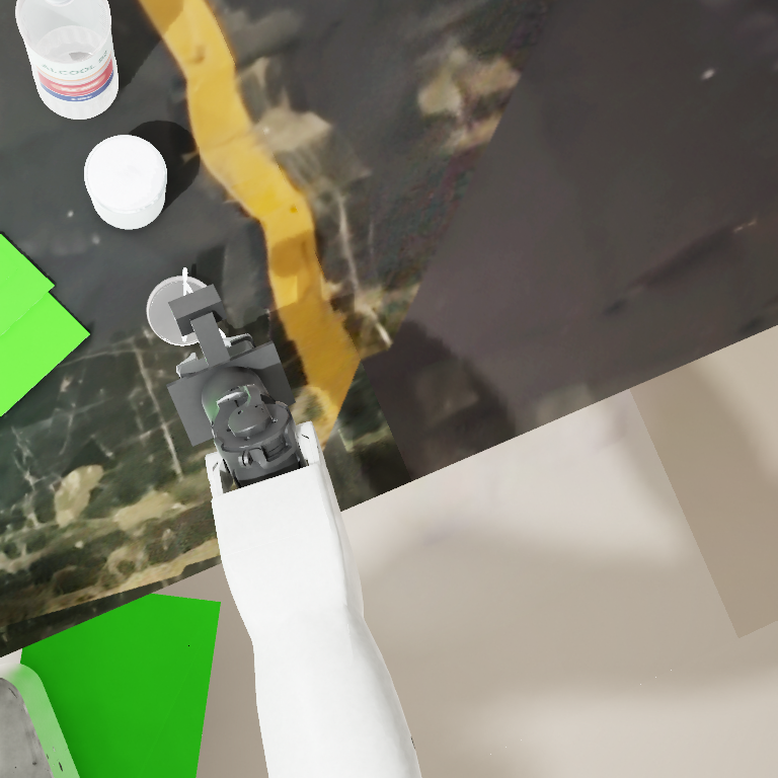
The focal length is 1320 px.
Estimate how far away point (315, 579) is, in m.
0.972
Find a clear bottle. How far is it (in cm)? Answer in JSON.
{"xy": [58, 58], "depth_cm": 119.0}
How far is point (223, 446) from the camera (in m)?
1.053
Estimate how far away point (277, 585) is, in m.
0.974
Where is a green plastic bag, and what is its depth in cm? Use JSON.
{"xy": [20, 352], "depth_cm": 131.1}
